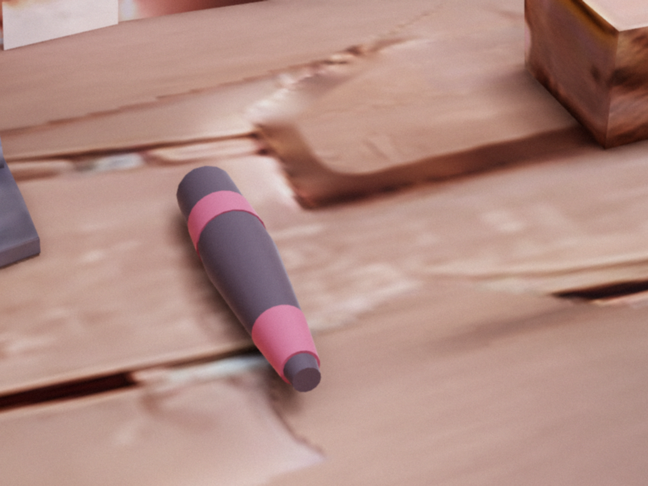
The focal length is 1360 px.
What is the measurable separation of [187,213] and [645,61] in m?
0.231

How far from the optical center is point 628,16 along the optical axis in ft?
2.029

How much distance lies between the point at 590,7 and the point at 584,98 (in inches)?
1.85

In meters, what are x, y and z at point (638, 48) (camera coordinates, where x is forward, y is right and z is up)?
(0.615, 0.142, 0.088)

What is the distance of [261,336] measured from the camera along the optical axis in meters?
0.462

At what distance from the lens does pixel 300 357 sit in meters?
0.449

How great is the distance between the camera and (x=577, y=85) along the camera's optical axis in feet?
2.145

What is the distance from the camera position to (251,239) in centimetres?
49.6

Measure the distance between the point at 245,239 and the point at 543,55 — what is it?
0.827ft

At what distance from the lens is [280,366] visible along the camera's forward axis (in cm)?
45.0

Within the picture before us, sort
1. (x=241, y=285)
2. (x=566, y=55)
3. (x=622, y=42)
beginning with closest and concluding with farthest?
(x=241, y=285) → (x=622, y=42) → (x=566, y=55)

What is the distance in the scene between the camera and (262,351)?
46.2 centimetres

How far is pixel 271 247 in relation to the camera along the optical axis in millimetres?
498

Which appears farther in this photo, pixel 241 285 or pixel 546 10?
pixel 546 10

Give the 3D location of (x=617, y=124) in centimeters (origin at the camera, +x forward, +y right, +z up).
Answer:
(63.6, 13.7, 5.5)

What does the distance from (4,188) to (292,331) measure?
0.158m

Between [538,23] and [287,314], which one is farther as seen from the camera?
[538,23]
